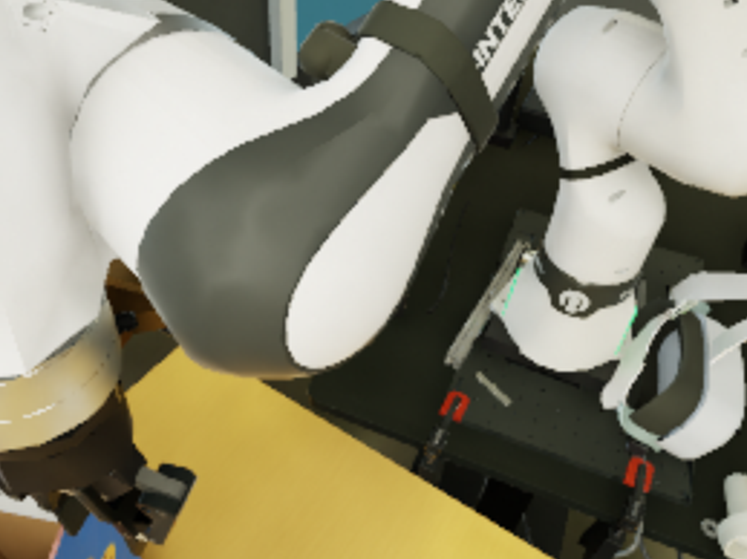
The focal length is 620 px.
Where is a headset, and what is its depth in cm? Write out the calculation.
Location: (693, 399)
Opposite edges: (655, 452), (727, 273)
Size in pixels = √((727 - 655)² + (452 - 273)²) = 193 px
Actual size ≈ 21.9 cm
Distance = focal length × actual size / size in pixels = 620 × 21.9 / 193 = 70.4 cm
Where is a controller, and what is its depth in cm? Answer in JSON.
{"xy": [745, 499], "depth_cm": 69.3}
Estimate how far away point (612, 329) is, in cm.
75.1
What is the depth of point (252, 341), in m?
0.191
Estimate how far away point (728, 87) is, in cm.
49.0
